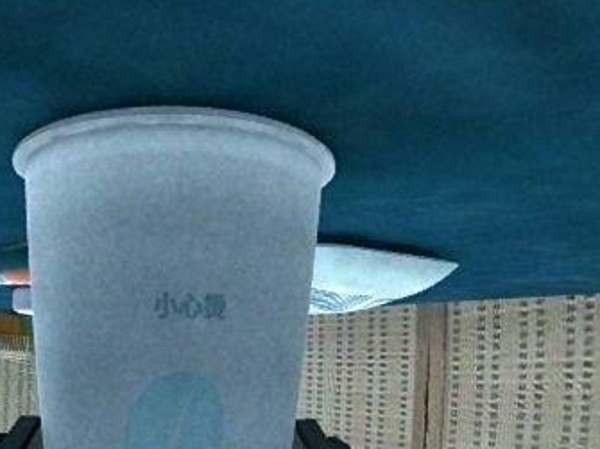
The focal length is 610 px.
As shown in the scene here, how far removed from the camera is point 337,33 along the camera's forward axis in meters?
0.086

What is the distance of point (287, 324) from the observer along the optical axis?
120 mm

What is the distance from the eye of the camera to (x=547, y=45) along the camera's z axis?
0.281ft

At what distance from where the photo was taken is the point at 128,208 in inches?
4.23

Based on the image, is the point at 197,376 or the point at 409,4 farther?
the point at 197,376

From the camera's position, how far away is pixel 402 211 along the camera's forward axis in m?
0.196

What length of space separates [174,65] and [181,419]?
0.204ft

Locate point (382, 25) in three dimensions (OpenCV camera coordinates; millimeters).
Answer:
(12, -28, 83)

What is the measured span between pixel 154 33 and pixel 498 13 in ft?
0.158

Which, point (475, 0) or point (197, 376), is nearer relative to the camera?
point (475, 0)

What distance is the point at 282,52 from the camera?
0.092 meters

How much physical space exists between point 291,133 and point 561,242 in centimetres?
16.3

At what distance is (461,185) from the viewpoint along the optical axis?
6.41 inches

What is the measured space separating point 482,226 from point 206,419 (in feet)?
0.461

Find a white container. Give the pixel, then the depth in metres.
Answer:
(126, 319), 0.105 metres

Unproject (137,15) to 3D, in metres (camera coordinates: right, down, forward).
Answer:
(-0.021, -0.029, 0.078)

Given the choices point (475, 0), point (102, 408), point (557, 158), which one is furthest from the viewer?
point (557, 158)

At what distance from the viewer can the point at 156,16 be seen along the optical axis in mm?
79
